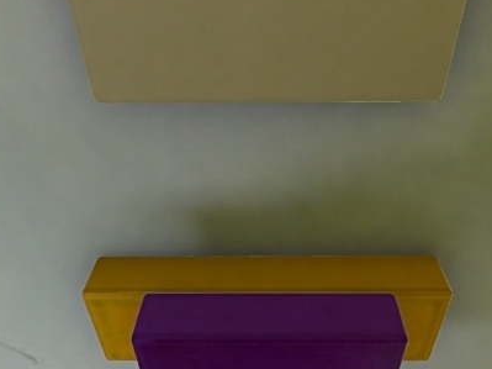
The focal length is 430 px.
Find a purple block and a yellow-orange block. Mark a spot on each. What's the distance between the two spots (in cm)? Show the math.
Purple block: at (257, 348), depth ≈ 9.2 cm
Yellow-orange block: at (412, 275), depth ≈ 10.5 cm
Difference in the image plane ≈ 4.0 cm
Depth difference = 10.5 - 9.2 = 1.3 cm
Total distance = sqrt(difference in the image plane^2 + depth difference^2) = sqrt(4.0^2 + 1.3^2) = 4.2 cm
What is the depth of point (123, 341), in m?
0.11
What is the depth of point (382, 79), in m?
0.07
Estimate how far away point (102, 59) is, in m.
0.07
